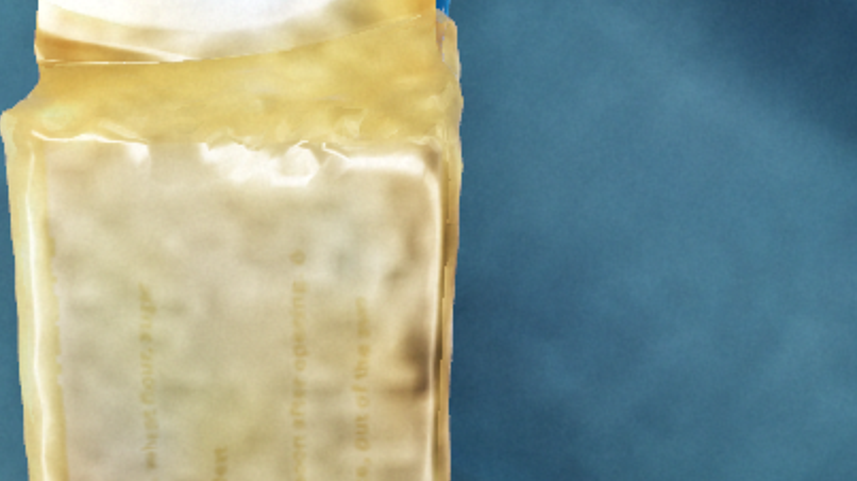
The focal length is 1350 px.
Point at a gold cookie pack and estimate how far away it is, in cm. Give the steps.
Location: (215, 290)
Edges: (19, 324), (452, 324)
Size in the image = 452 - 19 = 433 px
Real size: about 5.4 cm
Distance = focal length * real size / size in the image = 1350 * 5.4 / 433 = 16.8 cm
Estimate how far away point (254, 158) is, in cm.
16.2
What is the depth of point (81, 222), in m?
0.164
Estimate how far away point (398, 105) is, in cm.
16.6
